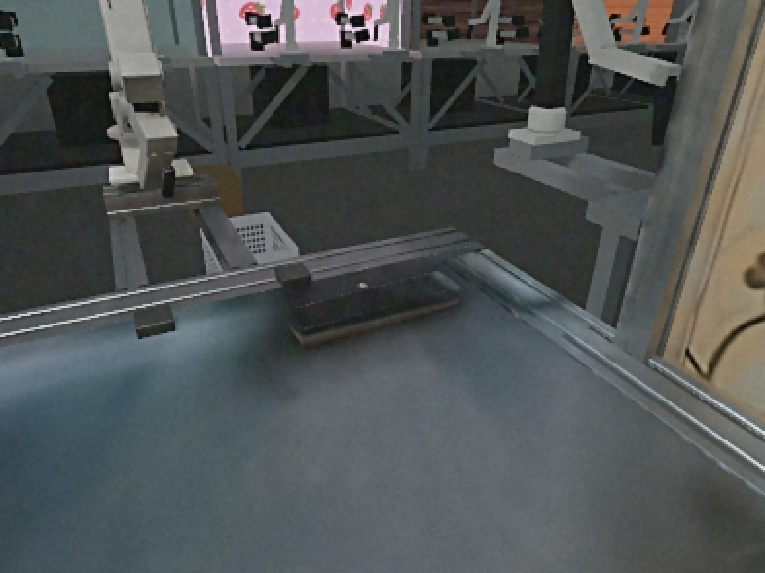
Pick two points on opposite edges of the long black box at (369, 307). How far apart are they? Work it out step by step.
Real size ≈ 15.4 cm
Opposite edges: (292, 330), (457, 283)
Apparent size = √((457 − 292)² + (330 − 283)²) = 172 px
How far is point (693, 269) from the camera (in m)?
0.372
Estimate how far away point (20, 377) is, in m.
0.381
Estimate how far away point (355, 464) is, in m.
0.311
